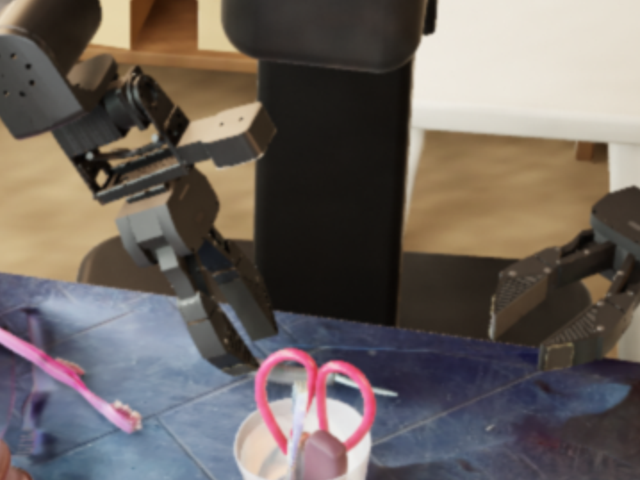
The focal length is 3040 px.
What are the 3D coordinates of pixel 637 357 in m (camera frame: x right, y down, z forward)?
(0.373, 0.138, 3.579)

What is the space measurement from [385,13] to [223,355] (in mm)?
332

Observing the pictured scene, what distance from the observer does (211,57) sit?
4054 mm

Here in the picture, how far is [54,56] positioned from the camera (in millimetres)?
2454

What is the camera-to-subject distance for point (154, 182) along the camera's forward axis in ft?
8.383

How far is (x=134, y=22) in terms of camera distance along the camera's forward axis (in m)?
4.056

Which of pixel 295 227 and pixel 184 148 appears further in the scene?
pixel 295 227

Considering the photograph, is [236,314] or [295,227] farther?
[295,227]

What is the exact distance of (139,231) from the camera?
8.379ft

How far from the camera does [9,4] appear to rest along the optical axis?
2488 mm

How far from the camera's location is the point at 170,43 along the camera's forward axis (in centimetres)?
407.5

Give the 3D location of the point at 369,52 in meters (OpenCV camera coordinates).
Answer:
(0.044, -0.165, 2.679)

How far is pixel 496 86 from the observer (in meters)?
3.430

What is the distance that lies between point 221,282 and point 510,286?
34.8cm

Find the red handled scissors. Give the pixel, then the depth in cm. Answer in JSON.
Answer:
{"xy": [316, 388], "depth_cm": 241.7}

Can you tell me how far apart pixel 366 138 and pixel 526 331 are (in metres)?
0.458

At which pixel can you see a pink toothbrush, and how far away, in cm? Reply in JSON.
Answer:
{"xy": [57, 370], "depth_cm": 264.0}

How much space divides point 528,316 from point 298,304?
0.358 meters
